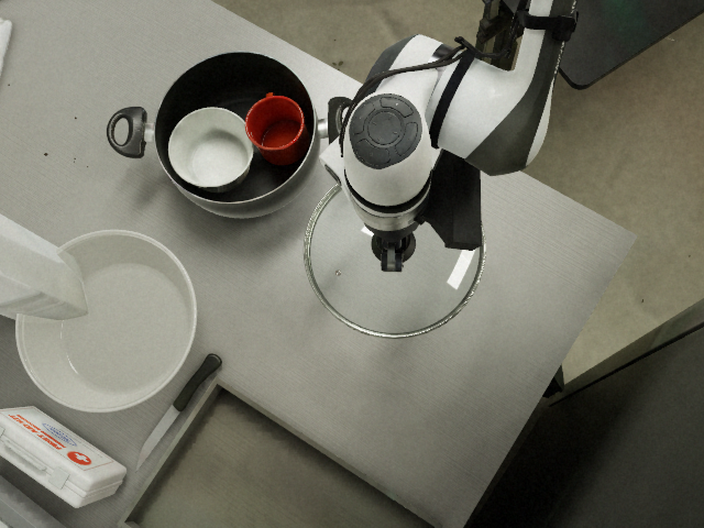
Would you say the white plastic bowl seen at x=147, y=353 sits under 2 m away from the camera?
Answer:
Yep.
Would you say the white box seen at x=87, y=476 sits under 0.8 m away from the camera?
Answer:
Nope.
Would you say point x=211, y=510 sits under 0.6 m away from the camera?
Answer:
Nope.
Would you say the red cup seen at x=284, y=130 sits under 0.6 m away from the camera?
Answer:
Nope.
